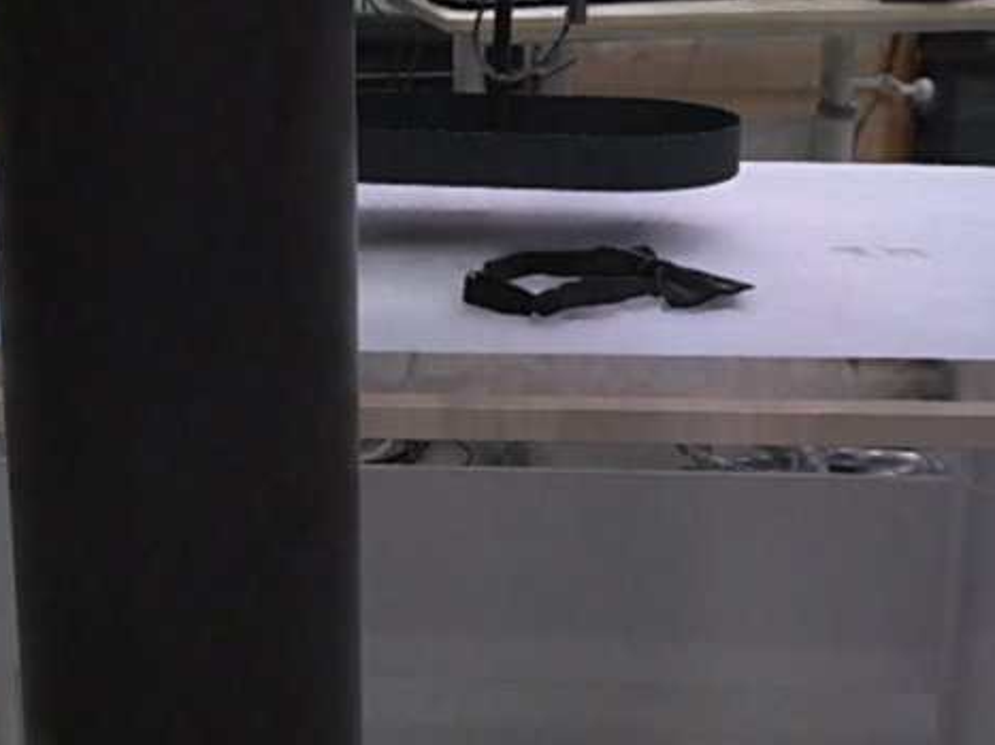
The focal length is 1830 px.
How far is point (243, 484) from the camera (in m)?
0.618
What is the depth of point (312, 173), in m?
0.611
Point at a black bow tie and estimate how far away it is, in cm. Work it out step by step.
Pixel: (672, 279)
Opposite edges: (464, 287), (709, 272)
Size in pixels = √((709 - 464)² + (287 - 272)²) = 245 px
Actual size ≈ 13.0 cm
Distance = focal length · actual size / size in pixels = 1830 · 13.0 / 245 = 97.1 cm
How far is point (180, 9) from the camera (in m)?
0.575
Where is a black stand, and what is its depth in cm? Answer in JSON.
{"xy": [429, 154], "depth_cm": 101.8}
